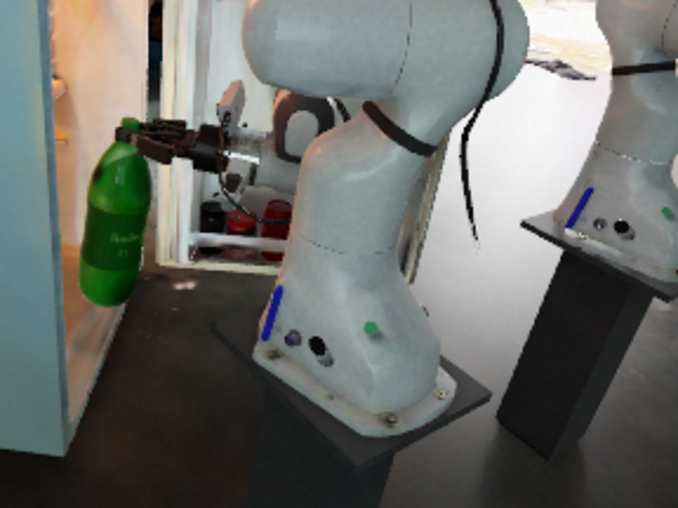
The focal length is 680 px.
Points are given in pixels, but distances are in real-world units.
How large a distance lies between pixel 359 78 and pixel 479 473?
0.86 m

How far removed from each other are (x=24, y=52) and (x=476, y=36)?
487 mm

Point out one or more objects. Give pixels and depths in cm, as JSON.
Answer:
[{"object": "green bottle", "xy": [133, 194], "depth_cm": 102.9}]

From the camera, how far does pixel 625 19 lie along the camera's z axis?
1.02 metres

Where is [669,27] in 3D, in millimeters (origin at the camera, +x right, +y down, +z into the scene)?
(426, -304, 980)

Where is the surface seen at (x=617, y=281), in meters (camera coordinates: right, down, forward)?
(0.405, 0.038, 1.112)

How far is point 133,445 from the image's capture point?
109.4 centimetres

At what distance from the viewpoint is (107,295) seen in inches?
43.77

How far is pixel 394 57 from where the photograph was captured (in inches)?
22.33

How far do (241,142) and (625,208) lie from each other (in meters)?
0.57

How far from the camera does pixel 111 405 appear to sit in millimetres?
1156

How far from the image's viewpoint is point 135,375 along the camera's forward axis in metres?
1.23

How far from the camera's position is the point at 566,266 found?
116.5 centimetres

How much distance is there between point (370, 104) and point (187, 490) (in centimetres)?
69.6

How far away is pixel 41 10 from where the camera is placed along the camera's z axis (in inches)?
27.39
